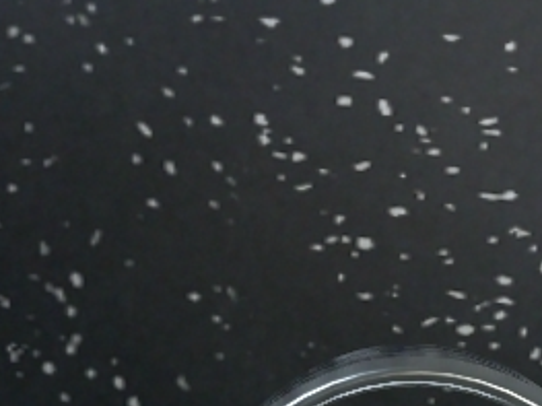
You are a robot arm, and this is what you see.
**Question:** Tell me which of pixel (442, 363) and pixel (71, 308) is more distant from the lens. Return JSON.
**Answer:** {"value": "pixel (71, 308)"}

**Question:** Pixel (21, 200) from pixel (114, 190), distance? (Unit: cm) Return JSON.
**Answer:** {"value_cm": 3.0}

**Question:** Depth to pixel (102, 167), please. (Unit: cm) Return JSON.
**Answer:** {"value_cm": 28.6}

**Question:** So how far away from us is pixel (21, 200) in this picture? (Unit: cm) Return JSON.
**Answer:** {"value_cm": 29.2}

